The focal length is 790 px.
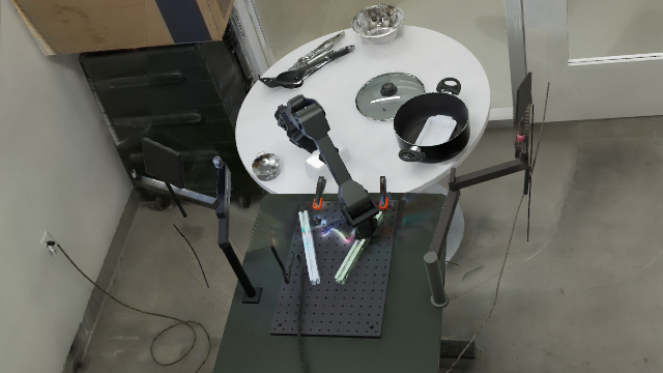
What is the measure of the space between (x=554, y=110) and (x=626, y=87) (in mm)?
308

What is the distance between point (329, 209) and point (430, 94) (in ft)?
1.819

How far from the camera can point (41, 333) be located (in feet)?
9.903

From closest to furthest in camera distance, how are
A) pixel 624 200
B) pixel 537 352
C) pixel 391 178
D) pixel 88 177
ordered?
pixel 391 178
pixel 537 352
pixel 624 200
pixel 88 177

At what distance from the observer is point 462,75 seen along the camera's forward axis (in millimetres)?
2791

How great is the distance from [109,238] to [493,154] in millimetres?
1735

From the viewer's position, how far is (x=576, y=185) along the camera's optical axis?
10.717 feet

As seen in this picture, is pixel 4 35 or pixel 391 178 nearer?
pixel 391 178

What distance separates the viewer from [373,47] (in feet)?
9.854

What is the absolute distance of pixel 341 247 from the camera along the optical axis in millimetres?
2268

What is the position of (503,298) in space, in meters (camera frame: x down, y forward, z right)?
(0.424, 2.996, 0.651)

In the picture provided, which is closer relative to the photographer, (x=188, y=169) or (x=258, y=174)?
(x=258, y=174)

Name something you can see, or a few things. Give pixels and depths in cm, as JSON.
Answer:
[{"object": "steel mixing bowl", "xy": [381, 20], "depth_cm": 306.3}, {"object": "large black pot", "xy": [410, 120], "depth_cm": 266.4}]

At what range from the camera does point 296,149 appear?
2730 mm

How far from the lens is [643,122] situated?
3407 millimetres

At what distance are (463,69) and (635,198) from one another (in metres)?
0.942

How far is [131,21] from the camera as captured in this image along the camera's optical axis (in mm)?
2903

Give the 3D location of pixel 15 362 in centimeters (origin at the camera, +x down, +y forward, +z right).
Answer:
(63.2, 285.9, -114.0)
